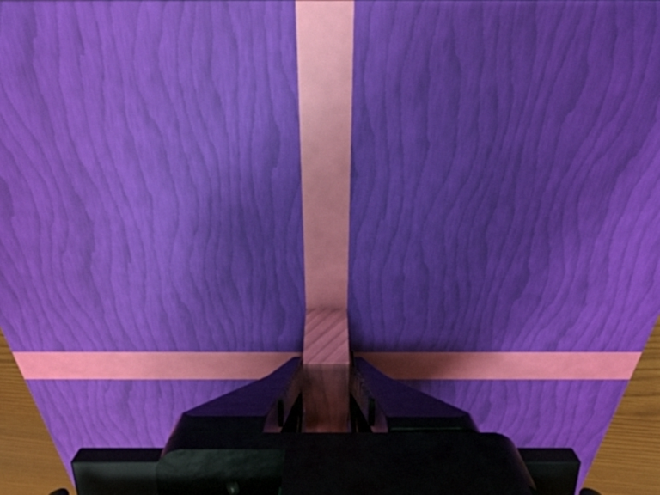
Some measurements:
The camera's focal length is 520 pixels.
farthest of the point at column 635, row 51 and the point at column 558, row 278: point at column 558, row 278
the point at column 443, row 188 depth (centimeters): 15
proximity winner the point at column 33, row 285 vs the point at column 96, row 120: point at column 96, row 120
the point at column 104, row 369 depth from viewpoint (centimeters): 19
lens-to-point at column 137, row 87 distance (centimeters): 14
